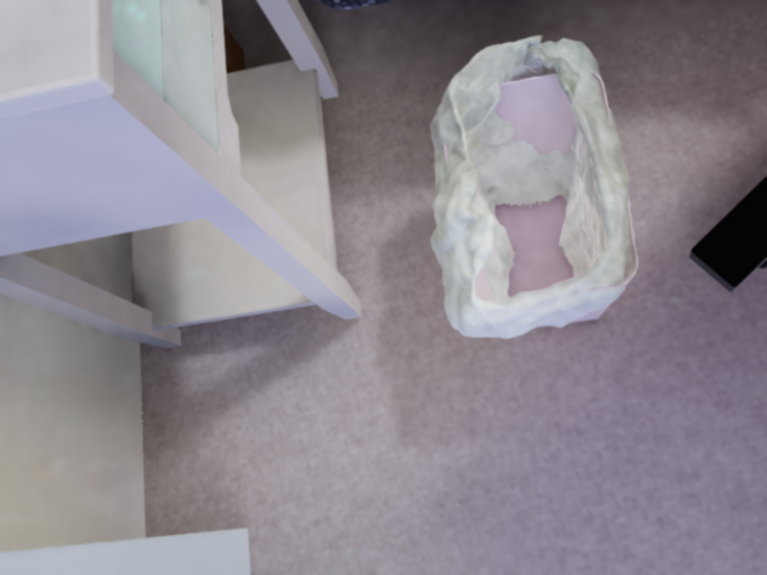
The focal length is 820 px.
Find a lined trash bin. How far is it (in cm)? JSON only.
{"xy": [517, 118], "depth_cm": 90.7}
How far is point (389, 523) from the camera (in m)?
1.03
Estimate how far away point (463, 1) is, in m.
1.19
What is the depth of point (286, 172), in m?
1.07
